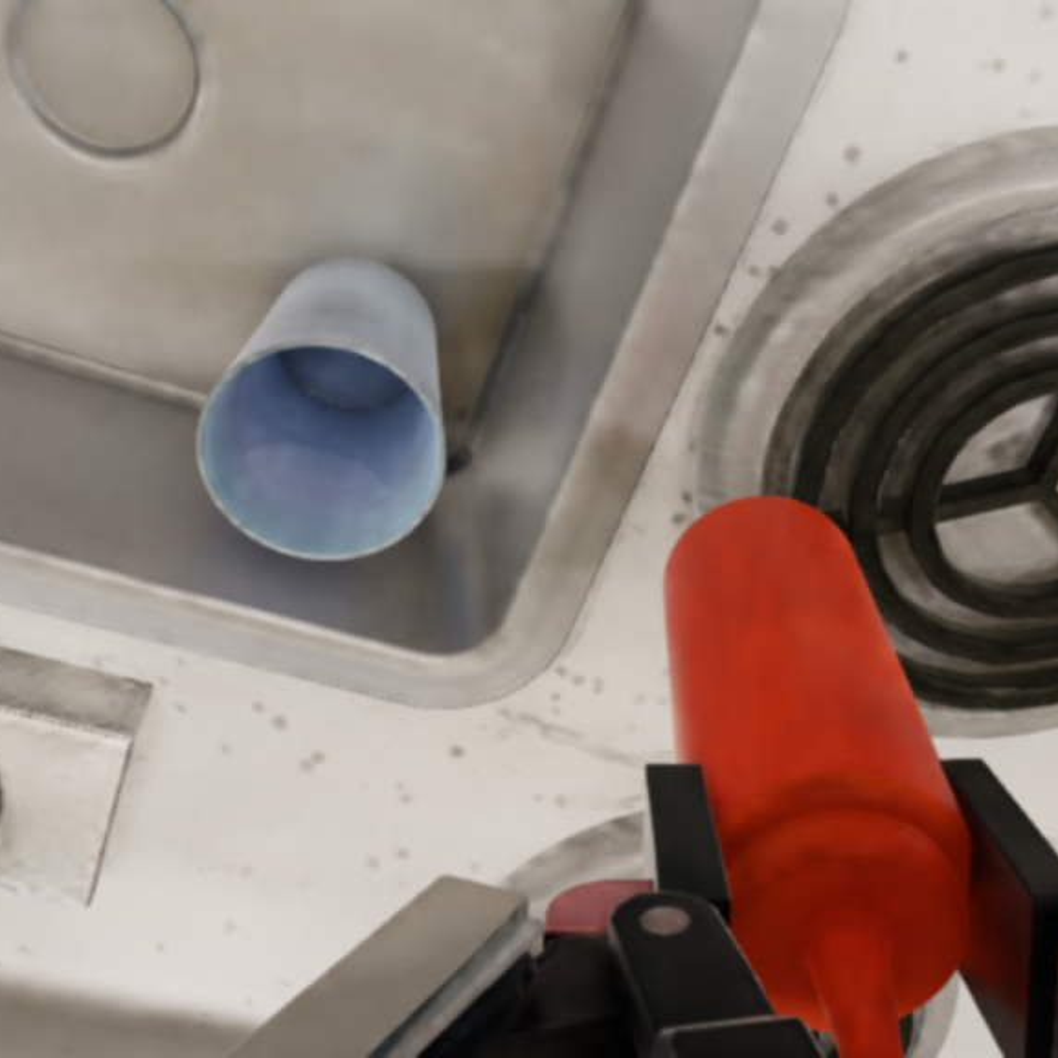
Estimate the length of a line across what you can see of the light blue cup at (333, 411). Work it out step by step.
Physical size ≈ 4.7 cm
Edge pixels: (244, 347), (440, 488)
Apparent size = sqrt((440 - 244)^2 + (488 - 347)^2) = 241 px
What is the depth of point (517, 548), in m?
0.274
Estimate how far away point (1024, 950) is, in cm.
13.1
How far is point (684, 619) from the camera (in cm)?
19.4
